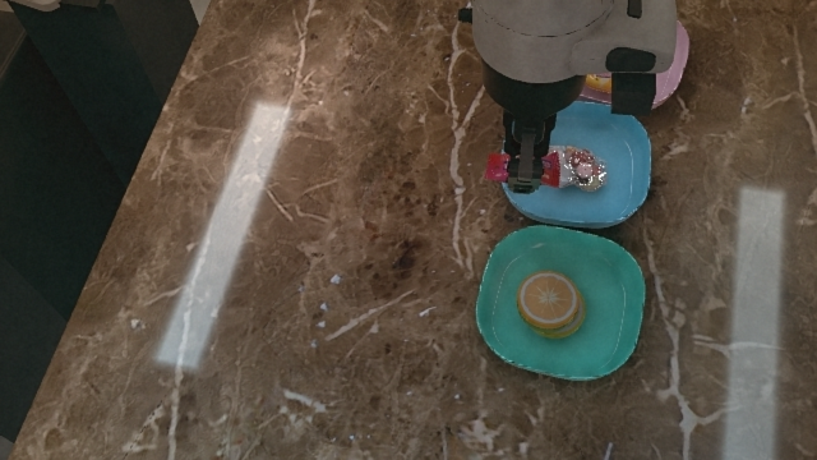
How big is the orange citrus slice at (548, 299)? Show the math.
Real size ≈ 5.0 cm
Endpoints: (517, 299), (579, 299)
Apparent size = 579 - 517 = 62 px
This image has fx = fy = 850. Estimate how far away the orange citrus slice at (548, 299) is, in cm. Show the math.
Distance from the camera = focal length × real size / apparent size = 850 × 5.0 / 62 = 68.5 cm
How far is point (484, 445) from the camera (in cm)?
66.5
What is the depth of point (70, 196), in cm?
120.0
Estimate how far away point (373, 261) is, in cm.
75.4
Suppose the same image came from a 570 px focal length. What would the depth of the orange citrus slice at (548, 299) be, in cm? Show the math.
Distance from the camera = focal length × real size / apparent size = 570 × 5.0 / 62 = 46.0 cm
